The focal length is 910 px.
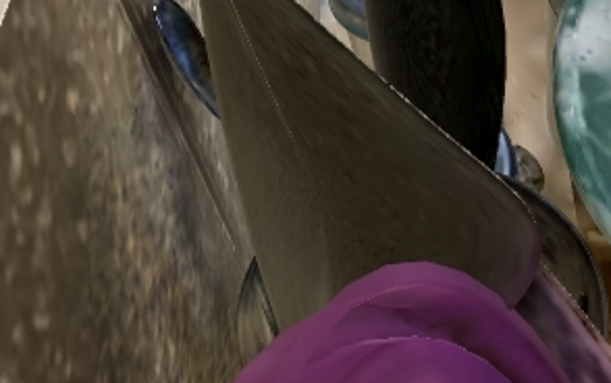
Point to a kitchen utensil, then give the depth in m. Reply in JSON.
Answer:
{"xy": [310, 165], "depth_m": 0.183}

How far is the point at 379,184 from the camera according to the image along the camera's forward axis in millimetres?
165

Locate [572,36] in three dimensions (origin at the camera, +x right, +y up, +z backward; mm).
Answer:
(139, 81, -477)

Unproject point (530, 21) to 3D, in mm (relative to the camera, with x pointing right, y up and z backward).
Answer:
(168, 127, -681)

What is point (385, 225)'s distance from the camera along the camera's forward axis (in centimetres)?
17.1

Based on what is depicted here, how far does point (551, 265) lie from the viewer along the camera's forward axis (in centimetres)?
32.1

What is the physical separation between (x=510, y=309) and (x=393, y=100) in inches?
1.55

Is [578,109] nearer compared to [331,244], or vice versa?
[331,244]

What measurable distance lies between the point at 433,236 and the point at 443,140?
0.02m

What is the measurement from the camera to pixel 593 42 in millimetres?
475

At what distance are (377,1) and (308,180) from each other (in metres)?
0.07

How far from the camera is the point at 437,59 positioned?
9.05 inches

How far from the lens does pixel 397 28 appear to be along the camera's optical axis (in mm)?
230

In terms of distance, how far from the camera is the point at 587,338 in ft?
0.53

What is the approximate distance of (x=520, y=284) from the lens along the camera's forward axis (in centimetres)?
14.8

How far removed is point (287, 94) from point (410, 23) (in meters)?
0.06
